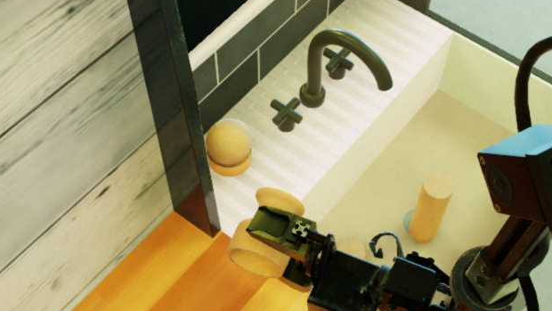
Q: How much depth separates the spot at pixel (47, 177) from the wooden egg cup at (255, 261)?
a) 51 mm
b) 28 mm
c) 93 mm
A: c
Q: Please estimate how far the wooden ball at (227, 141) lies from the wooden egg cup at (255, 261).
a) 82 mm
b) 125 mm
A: b
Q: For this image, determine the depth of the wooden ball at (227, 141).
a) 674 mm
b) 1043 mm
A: a
